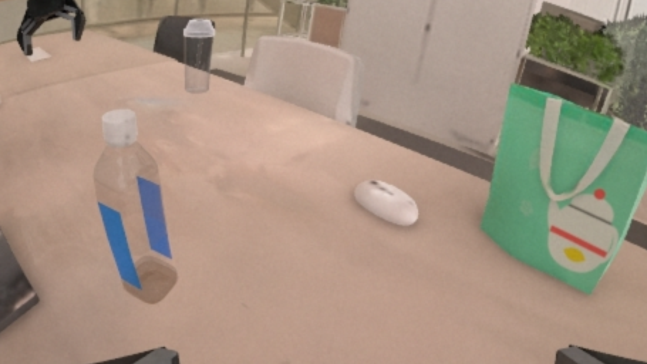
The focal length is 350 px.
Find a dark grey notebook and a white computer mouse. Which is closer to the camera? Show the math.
Dark grey notebook: pixel (6, 290), depth ≈ 23.5 cm
White computer mouse: pixel (383, 196), depth ≈ 55.8 cm
Compare the depths: 23.5 < 55.8
Answer: dark grey notebook
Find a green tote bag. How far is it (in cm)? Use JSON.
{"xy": [559, 215], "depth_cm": 46.7}
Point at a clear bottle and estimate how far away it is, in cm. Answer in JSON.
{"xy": [142, 192], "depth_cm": 26.9}
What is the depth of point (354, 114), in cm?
104.2
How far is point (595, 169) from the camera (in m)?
0.417
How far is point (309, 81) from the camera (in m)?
1.121
